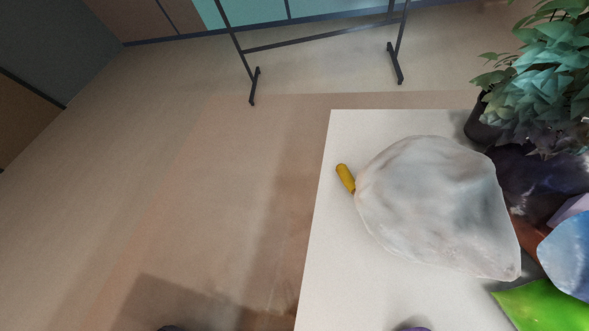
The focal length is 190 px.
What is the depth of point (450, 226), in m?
0.245
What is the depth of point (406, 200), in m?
0.264
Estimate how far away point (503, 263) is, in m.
0.221
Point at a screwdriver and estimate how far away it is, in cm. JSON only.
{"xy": [344, 170], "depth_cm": 43.9}
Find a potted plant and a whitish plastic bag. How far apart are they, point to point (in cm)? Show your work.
Potted plant: at (506, 113), depth ≈ 28.3 cm
Whitish plastic bag: at (424, 214), depth ≈ 25.3 cm
Offset in the image plane ≈ 19.7 cm
Depth offset = 28.3 - 25.3 = 3.0 cm
Distance = √(offset in the image plane² + depth offset²) = √(19.7² + 3.0²) = 19.9 cm
